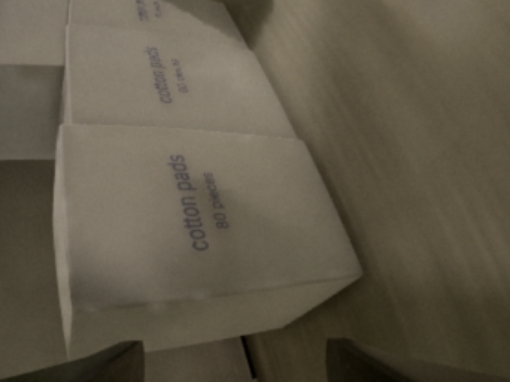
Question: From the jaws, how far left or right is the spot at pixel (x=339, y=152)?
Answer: The arm's lateral step to align the jaws with the spot at pixel (x=339, y=152) is 6 centimetres right.

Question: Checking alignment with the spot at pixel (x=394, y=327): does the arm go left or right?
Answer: To reach the spot at pixel (x=394, y=327), the hand has to go right.

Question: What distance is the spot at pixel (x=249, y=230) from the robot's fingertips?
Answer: The straight-line distance between the gripper tips and the spot at pixel (x=249, y=230) is 8 centimetres.

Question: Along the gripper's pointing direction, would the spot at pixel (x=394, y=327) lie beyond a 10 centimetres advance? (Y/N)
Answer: N

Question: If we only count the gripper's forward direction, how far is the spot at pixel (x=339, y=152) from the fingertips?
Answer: In the pointing direction, the distance still to close between the jaws and the spot at pixel (x=339, y=152) is 9 centimetres.

